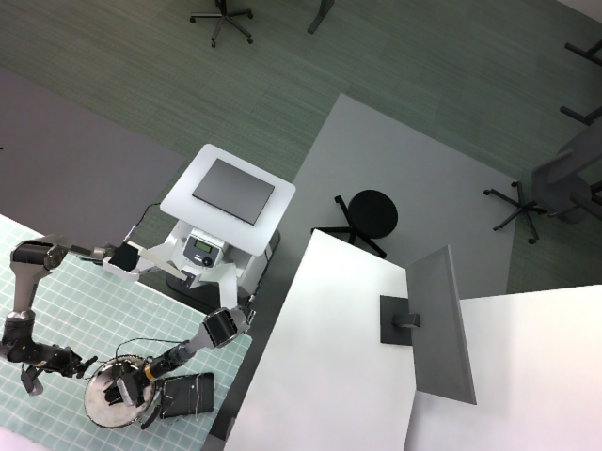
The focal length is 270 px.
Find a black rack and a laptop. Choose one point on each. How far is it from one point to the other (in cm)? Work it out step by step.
Black rack: pixel (177, 386), depth ≈ 107.9 cm
Laptop: pixel (241, 190), depth ≈ 132.0 cm
Difference across the image ≈ 83.1 cm
Depth difference = 132.0 - 107.9 = 24.1 cm
Total distance = √(difference across the image² + depth difference²) = √(83.1² + 24.1²) = 86.5 cm
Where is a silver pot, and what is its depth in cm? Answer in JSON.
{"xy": [149, 423], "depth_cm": 90.7}
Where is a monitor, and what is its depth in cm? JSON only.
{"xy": [435, 338], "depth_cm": 104.3}
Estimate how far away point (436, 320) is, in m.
1.06
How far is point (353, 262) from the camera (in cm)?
138.8
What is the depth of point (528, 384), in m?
0.87
